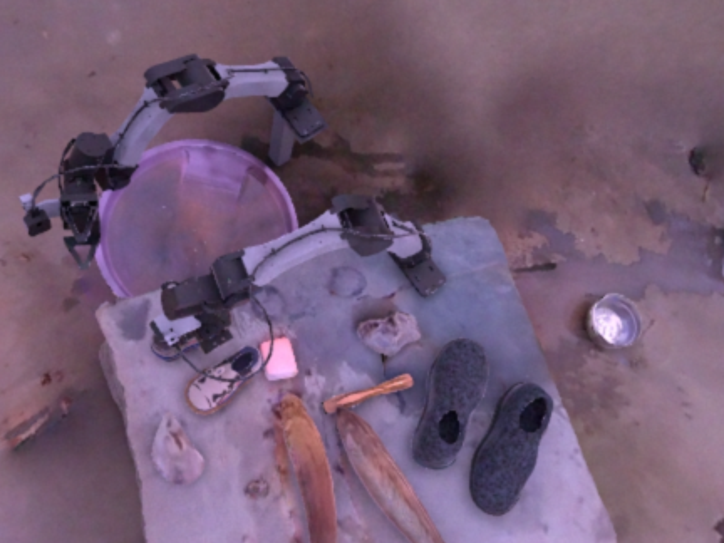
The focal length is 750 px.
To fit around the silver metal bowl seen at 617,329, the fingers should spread 16 centimetres.
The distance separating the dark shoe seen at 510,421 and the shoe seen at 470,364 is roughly 14 centimetres.
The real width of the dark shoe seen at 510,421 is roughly 12 centimetres.
